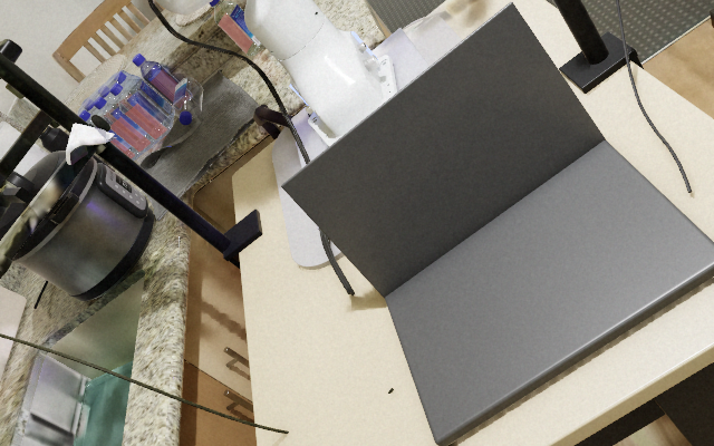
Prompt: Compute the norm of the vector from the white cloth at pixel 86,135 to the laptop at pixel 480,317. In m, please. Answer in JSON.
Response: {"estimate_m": 0.62}

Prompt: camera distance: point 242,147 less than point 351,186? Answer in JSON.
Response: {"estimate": false}

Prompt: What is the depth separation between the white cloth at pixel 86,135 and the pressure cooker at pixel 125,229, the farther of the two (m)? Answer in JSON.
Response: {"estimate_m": 0.43}

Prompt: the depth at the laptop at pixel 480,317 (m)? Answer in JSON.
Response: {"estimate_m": 0.74}

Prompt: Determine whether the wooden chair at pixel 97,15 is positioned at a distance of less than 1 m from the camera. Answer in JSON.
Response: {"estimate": false}

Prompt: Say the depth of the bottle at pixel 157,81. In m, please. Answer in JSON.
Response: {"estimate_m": 1.78}

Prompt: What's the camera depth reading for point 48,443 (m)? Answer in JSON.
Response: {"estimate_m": 1.36}

